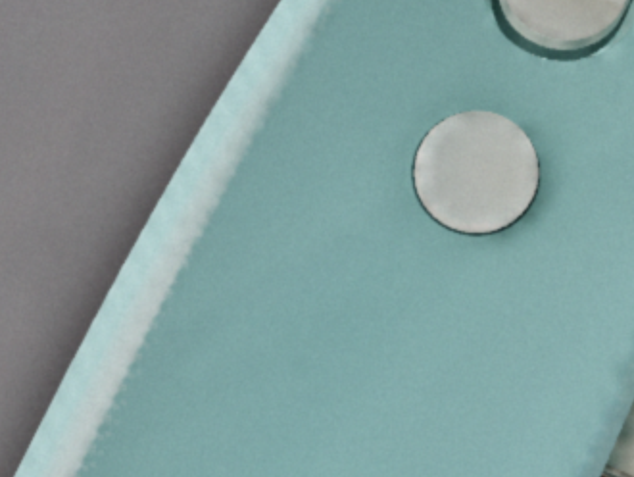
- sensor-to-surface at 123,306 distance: 0.108m
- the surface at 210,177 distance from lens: 0.110m
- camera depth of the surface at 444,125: 0.108m
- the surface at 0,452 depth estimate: 0.131m
